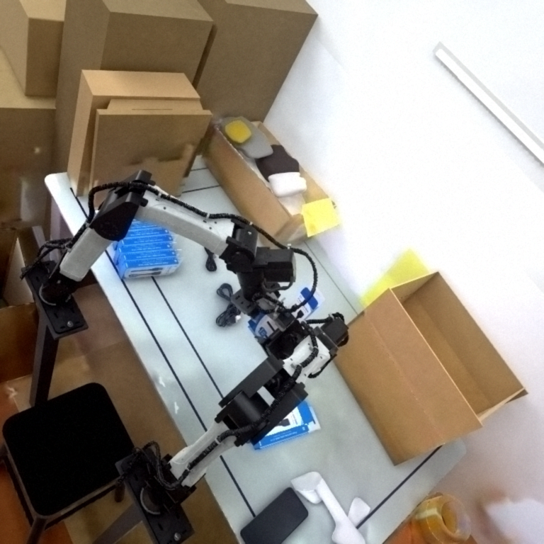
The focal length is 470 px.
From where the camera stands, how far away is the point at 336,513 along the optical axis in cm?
114.1

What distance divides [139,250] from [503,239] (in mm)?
975

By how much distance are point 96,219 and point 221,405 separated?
408mm

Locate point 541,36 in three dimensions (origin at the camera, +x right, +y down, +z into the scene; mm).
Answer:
(607, -530, 1049)

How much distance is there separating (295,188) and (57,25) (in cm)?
82.7

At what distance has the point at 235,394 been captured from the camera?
0.765 m

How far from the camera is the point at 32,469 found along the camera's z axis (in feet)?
3.915

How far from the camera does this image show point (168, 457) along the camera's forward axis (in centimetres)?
92.0

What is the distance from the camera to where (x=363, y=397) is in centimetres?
134.9

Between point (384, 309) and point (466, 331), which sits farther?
point (466, 331)

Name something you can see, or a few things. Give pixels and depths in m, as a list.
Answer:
- stool [48,448]: 1.236 m
- black phone [294,513]: 1.096 m
- large brown cardboard box [416,370]: 1.193 m

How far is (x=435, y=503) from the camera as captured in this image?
1.199m

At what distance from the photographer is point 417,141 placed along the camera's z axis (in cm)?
133.5

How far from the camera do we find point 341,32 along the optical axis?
4.674 feet

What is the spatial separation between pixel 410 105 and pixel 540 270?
567 millimetres

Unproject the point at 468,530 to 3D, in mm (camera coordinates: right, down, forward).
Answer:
(503, 661, 1193)

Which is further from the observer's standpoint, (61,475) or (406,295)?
(406,295)

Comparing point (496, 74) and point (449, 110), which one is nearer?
point (496, 74)
